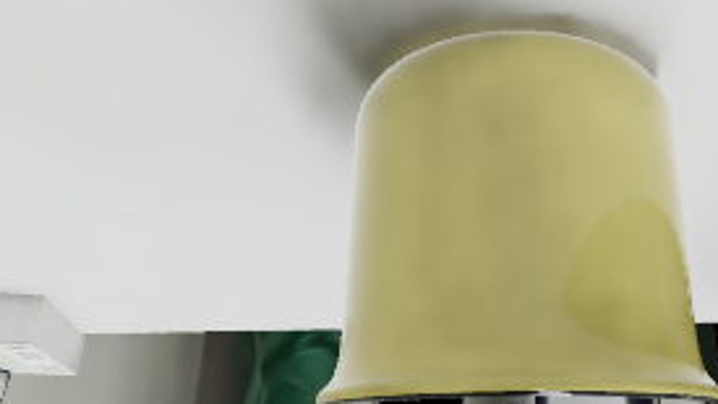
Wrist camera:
(1) Report the depth value at the yellow mug located at 523,144. (Unit: cm) Reply in plain English.
Solution: 15.9 centimeters.
(2) From where the camera is, is the spot at 144,269 the more distant one compared to the spot at 473,16? (yes/no)
Solution: Yes
(3) What distance is there between the yellow mug located at 523,144 and the spot at 144,269 in cm? Reply in plain English.
Solution: Roughly 35.1 centimeters.
(4) Please identify which of the spot at 640,209 and the spot at 238,131 is nearest the camera. Reply in plain English.
Solution: It looks like the spot at 640,209 is nearer.
(5) Who is nearer to the camera, the spot at 199,157 or the spot at 283,288? Reply in plain English.
Solution: The spot at 199,157 is nearer.
